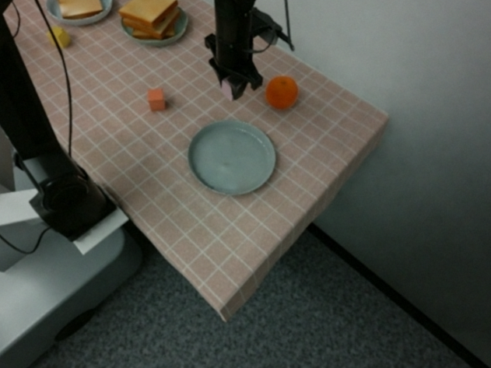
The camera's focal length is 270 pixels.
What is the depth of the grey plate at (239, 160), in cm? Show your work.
Physical size ≈ 17.8 cm
Edges: (202, 128), (259, 185)
Apparent size = sqrt((259 - 202)^2 + (185 - 128)^2) = 81 px
Distance = focal length * physical size / apparent size = 270 * 17.8 / 81 = 59.3 cm
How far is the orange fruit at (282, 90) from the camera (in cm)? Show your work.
Physical size ≈ 7.4 cm
Edges: (282, 75), (282, 109)
Apparent size = 109 - 75 = 34 px
Distance = focal length * physical size / apparent size = 270 * 7.4 / 34 = 58.8 cm
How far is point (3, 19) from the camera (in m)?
0.21
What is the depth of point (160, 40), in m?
0.70
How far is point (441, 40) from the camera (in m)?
0.49
